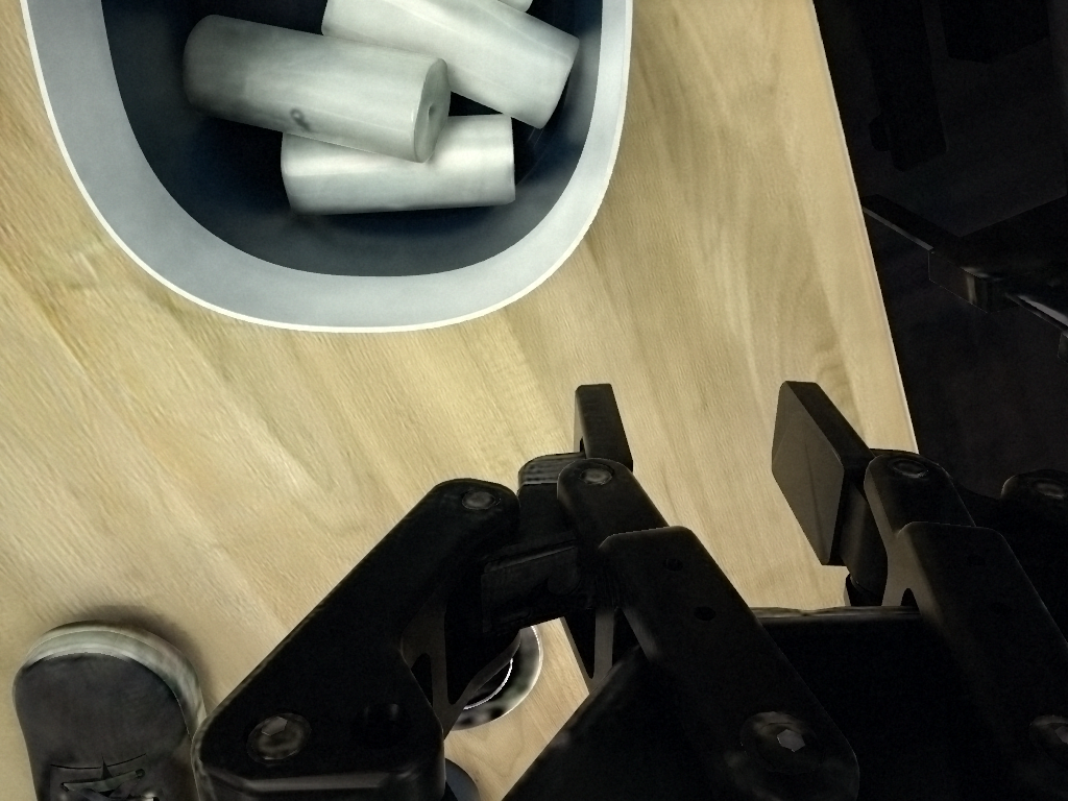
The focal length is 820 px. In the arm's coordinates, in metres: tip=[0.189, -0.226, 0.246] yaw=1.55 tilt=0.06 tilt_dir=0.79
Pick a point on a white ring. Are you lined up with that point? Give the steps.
White ring: at (202, 269)
Where the gripper would land: (584, 214)
Error right in the image ≈ -0.115 m
Error up in the image ≈ 0.016 m, after correcting for the viewing angle (in raw pixels, the point is below the landing spot)
Image right, in the arm's axes = (cos(yaw), sin(yaw)) = (cos(1.55), sin(1.55)) = (0.021, 1.000)
Image up, in the arm's axes = (-sin(yaw), cos(yaw)) = (-1.000, 0.021)
Move = error right · image right + error up · image up = -0.115 · (0.021, 1.000) + 0.016 · (-1.000, 0.021) = (-0.018, -0.115) m
New position = tip + move = (0.189, -0.226) + (-0.018, -0.115) = (0.171, -0.341) m
Distance to move = √((-0.018)² + (-0.115)²) = 0.116 m
Lined up (within 0.02 m)? 0.116 ≥ 0.02, so no
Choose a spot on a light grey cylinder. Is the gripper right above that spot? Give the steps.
Light grey cylinder: at (258, 65)
Where the gripper would land: (584, 214)
Error right in the image ≈ -0.109 m
Error up in the image ≈ 0.060 m
Image right, in the arm's axes = (cos(yaw), sin(yaw)) = (cos(1.55), sin(1.55)) = (0.021, 1.000)
Image up, in the arm's axes = (-sin(yaw), cos(yaw)) = (-1.000, 0.021)
Move = error right · image right + error up · image up = -0.109 · (0.021, 1.000) + 0.060 · (-1.000, 0.021) = (-0.062, -0.108) m
New position = tip + move = (0.189, -0.226) + (-0.062, -0.108) = (0.127, -0.334) m
Distance to move = √((-0.062)² + (-0.108)²) = 0.125 m
Lined up (within 0.02 m)? 0.125 ≥ 0.02, so no
